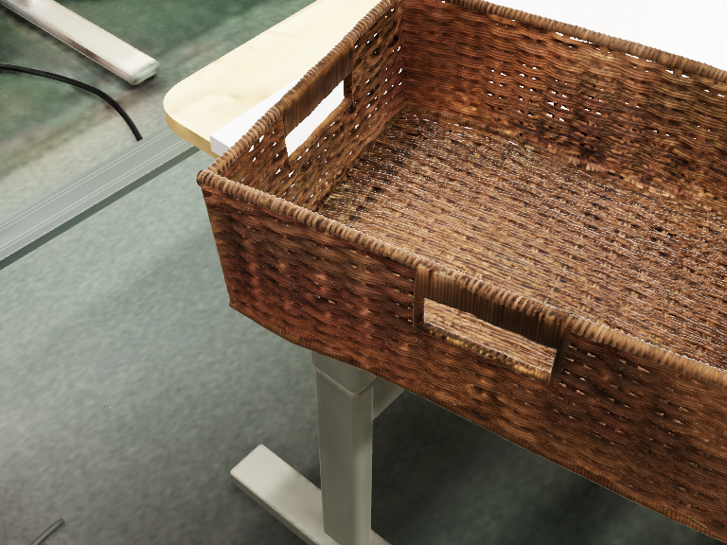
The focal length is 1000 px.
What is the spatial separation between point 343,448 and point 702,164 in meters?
0.512

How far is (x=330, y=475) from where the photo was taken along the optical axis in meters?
1.124

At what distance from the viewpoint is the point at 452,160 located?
0.773m

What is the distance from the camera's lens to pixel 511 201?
0.741m

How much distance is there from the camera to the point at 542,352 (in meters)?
0.643

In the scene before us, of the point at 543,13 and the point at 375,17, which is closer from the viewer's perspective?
the point at 375,17

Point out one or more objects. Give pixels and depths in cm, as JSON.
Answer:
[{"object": "brown woven basket", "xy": [483, 307], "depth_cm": 53.7}]

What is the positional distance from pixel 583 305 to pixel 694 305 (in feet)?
0.249

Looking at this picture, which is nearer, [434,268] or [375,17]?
[434,268]

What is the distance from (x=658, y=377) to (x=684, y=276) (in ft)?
0.651

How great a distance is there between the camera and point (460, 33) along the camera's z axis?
750mm

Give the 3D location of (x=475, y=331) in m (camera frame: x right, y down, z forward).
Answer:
(0.074, 0.039, 0.654)

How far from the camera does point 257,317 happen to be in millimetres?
665

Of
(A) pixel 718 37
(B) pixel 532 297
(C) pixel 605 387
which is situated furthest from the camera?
(A) pixel 718 37

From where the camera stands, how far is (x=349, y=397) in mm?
982

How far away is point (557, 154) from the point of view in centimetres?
77.7

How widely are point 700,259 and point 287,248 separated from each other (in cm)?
30.3

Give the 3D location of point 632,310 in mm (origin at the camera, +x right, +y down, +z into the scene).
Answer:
(181, 26, 668)
